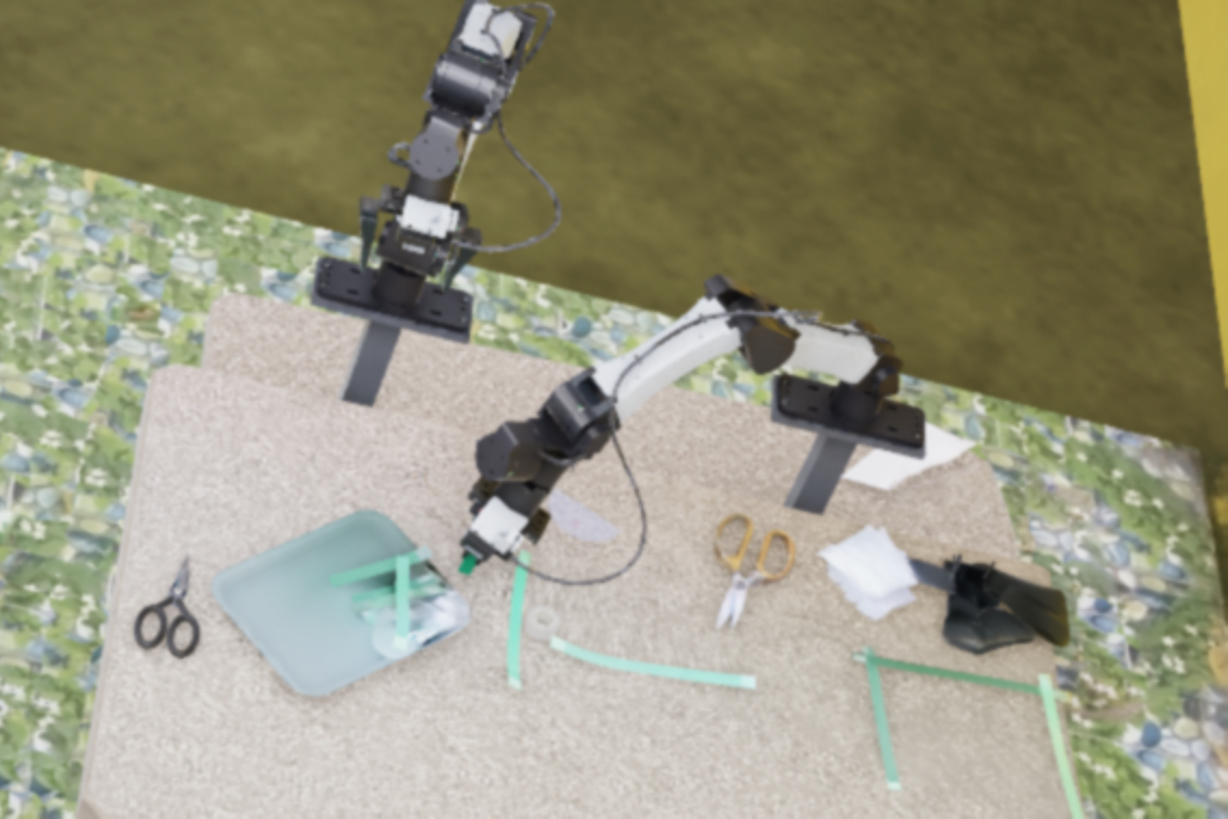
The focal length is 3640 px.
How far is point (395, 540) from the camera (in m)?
4.482
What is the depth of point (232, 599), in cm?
435.3
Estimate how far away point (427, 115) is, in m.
4.216
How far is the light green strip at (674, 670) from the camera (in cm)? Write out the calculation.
Physical size ≈ 26.4 cm
Edges: (550, 645), (755, 687)
Apparent size = √((755 − 550)² + (687 − 645)²) = 209 px
Distance from the camera = focal length × physical size ÷ apparent size = 3640 × 26.4 ÷ 209 = 459.8 cm
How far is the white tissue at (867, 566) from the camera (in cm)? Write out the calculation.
Physical size ≈ 11.1 cm
Edges: (851, 536), (891, 608)
Apparent size = √((891 − 851)² + (608 − 536)²) = 82 px
Distance from the camera = focal length × physical size ÷ apparent size = 3640 × 11.1 ÷ 82 = 492.7 cm
